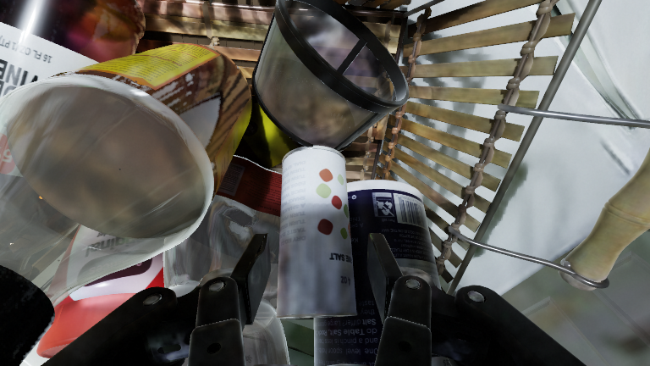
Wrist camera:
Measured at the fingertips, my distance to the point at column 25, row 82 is 15.4 cm.
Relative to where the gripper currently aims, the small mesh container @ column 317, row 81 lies 0.1 cm left and 8.0 cm up.
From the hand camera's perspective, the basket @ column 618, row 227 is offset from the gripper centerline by 0.6 cm up.
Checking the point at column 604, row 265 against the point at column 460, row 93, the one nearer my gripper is the point at column 460, row 93.
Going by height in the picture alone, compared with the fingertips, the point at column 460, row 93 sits higher.
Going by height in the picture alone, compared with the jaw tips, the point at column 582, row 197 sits higher.
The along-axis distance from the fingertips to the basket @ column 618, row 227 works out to 1.0 cm.
